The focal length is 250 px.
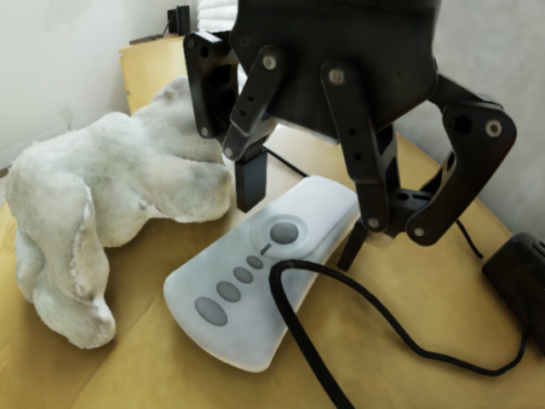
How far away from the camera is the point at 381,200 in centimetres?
8.7

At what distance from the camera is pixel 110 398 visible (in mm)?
80

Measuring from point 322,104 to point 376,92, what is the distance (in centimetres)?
2.1

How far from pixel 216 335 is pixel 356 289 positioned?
2.76 inches

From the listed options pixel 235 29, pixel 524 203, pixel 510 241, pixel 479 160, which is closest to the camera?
pixel 479 160

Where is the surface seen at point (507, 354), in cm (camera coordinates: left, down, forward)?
(-15.6, 9.9, 9.4)

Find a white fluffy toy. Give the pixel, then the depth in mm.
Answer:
(83, 214), 88 mm

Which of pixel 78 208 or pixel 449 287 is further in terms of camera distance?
pixel 449 287

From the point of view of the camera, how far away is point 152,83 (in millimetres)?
1170

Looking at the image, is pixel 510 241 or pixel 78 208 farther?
pixel 510 241

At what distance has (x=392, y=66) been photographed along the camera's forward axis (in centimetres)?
6.1

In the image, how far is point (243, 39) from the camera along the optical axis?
8.6cm

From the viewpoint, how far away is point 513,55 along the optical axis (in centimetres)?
12.9

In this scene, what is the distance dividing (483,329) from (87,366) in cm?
23.8

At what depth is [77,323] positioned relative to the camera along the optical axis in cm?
8.6

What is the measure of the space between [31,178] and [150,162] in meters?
0.066

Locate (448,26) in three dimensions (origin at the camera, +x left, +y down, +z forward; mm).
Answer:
(-194, -196, 181)

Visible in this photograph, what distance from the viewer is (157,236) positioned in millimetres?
158
